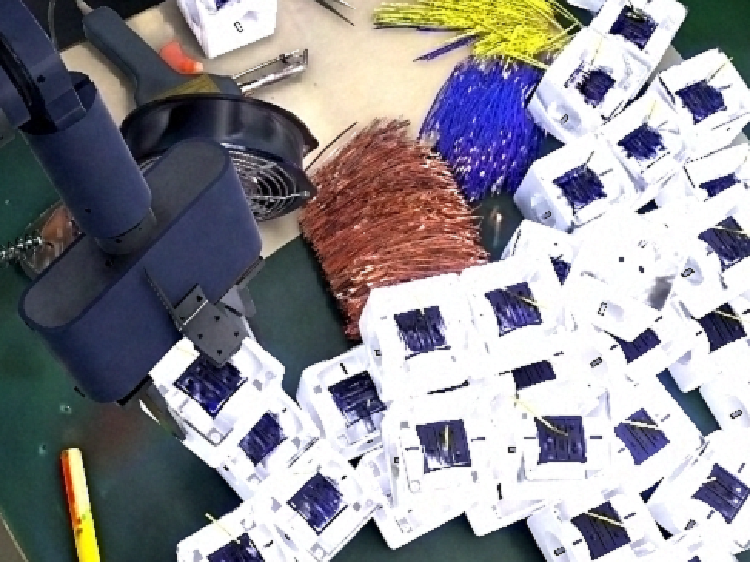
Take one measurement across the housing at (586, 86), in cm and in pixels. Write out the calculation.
True size ≈ 10.4 cm
Opposite edges: (551, 135), (615, 46)
Apparent size = √((615 − 551)² + (135 − 46)²) = 110 px
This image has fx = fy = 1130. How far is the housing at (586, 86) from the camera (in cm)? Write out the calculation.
Distance = focal length × true size / apparent size = 1130 × 10.4 / 110 = 106.8 cm
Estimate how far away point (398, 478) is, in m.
0.907
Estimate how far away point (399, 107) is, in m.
1.144
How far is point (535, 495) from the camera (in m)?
0.921
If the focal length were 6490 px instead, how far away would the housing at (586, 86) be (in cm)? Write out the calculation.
Distance = focal length × true size / apparent size = 6490 × 10.4 / 110 = 613.6 cm
